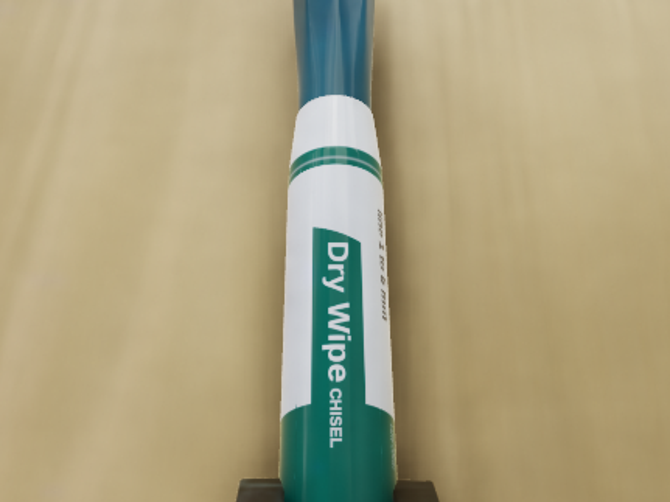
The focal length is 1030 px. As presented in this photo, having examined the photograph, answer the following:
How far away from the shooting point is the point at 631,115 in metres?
0.22

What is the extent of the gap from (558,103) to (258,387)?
0.09 meters

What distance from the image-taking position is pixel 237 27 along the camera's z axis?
0.23 m

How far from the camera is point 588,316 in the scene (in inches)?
7.64

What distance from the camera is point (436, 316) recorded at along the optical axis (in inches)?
7.61

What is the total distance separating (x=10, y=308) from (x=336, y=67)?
0.08 metres

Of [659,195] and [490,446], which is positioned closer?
[490,446]

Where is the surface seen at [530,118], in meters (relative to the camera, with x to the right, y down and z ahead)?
(0.041, -0.027, 0.217)

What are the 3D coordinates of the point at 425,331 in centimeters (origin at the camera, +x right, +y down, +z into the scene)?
(1.7, 1.5, 19.2)

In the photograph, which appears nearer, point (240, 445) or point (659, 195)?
point (240, 445)

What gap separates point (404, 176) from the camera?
0.686 ft

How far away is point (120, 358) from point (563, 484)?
82 mm

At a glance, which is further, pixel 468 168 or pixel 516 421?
pixel 468 168

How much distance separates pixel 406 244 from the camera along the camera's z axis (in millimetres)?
201

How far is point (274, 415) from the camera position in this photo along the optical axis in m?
0.18

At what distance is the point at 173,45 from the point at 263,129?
0.03 m

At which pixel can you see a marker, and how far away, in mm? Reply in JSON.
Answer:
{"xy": [347, 216], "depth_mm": 179}

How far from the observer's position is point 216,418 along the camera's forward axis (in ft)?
0.60
